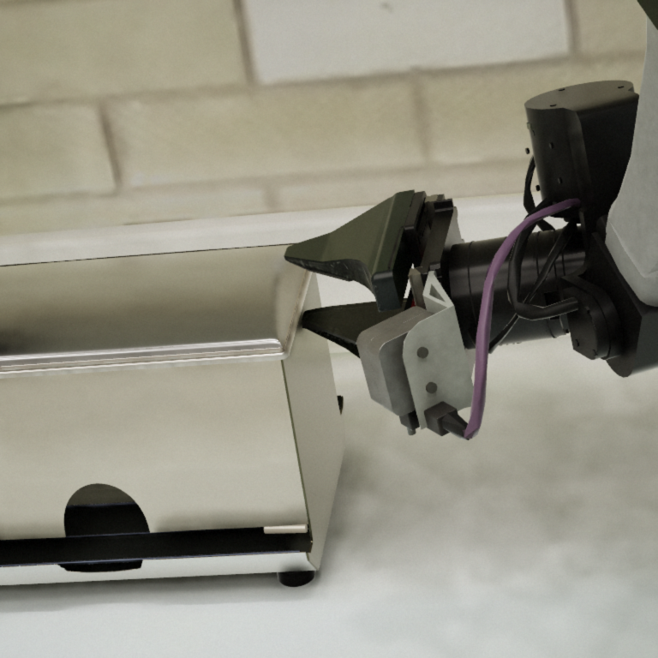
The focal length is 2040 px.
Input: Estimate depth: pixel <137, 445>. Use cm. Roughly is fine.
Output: 114 centimeters.
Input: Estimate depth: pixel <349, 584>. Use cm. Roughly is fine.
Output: 116 centimeters.
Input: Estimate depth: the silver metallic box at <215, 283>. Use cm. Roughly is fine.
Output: 114 centimeters.
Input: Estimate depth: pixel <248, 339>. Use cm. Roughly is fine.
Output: 110 centimeters.
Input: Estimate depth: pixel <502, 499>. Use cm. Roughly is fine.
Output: 122 centimeters.
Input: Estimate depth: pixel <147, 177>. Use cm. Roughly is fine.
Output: 139 centimeters.
